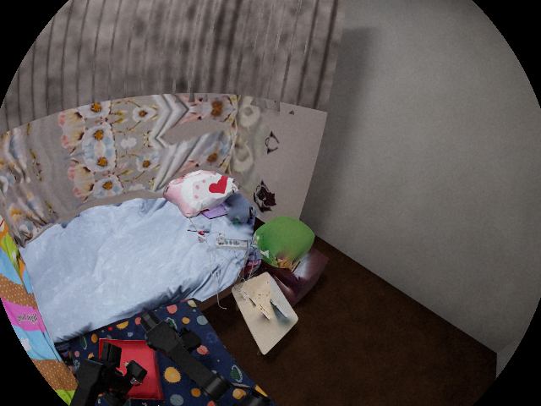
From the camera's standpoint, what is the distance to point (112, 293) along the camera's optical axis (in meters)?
0.612

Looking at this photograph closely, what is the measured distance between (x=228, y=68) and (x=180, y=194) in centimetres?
94.6

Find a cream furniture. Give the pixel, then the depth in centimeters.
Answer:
[265,297], 111.9 centimeters

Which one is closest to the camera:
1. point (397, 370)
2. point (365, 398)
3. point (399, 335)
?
point (365, 398)

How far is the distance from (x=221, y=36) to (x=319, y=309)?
209.5cm

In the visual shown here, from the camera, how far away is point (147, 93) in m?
0.882

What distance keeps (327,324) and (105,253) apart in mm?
1523

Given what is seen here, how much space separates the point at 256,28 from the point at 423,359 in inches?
110.10

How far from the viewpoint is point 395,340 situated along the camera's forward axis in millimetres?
1087

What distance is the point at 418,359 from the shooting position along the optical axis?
0.896 m

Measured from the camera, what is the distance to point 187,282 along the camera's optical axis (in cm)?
80.4

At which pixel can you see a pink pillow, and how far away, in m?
(182, 193), 1.172 m

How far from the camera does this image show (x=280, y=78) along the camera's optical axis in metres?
1.003

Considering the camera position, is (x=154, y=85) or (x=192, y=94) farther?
(x=192, y=94)

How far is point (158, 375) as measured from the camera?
1.397ft

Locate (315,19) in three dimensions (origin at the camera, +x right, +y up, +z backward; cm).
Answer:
(25.9, 105.2, -75.9)

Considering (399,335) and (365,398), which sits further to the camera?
(399,335)

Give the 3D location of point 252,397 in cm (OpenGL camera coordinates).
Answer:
(-3.2, -34.2, -22.5)

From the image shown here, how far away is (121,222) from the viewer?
3.037 ft
